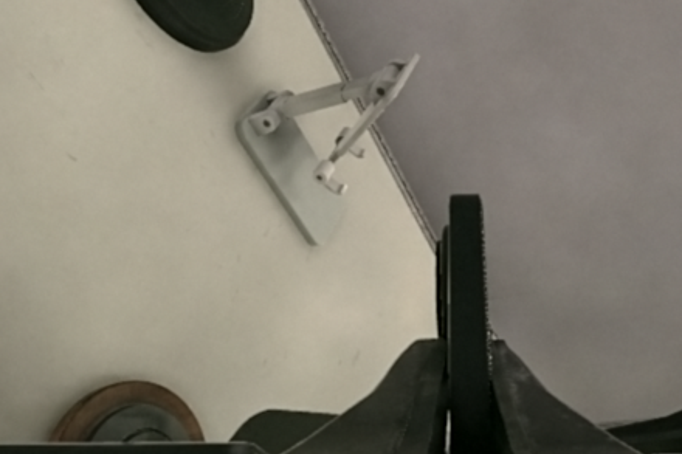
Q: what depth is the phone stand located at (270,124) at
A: 18.0 inches
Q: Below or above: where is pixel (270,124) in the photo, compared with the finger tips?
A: above
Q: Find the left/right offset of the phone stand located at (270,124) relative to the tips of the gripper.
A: left: 4.9 inches
